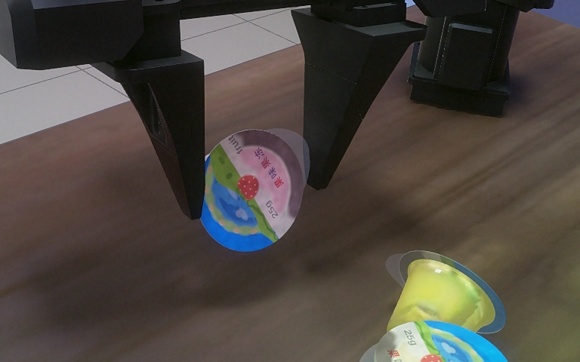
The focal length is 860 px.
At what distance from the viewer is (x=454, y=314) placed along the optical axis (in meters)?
0.335

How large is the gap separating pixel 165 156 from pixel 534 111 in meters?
0.318

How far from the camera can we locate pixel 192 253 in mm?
397

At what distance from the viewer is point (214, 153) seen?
335 millimetres

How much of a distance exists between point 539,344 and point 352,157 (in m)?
0.162

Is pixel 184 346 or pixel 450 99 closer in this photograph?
pixel 184 346

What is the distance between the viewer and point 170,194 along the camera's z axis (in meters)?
0.437

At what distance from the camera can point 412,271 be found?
0.353 metres

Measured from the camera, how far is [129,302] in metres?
0.365

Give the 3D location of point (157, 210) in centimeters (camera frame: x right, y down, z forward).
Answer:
(-6.5, 1.4, 42.4)

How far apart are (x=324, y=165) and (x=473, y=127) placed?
21.1cm

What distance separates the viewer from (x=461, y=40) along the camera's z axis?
522 millimetres

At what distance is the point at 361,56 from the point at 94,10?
0.107 m

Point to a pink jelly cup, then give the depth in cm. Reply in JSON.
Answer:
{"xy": [244, 164], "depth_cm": 34.3}

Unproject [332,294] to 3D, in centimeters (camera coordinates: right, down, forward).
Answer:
(1.9, 5.0, 38.3)

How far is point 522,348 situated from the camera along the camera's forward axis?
36.5 centimetres

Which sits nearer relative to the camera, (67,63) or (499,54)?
(67,63)

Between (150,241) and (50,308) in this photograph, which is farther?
(150,241)
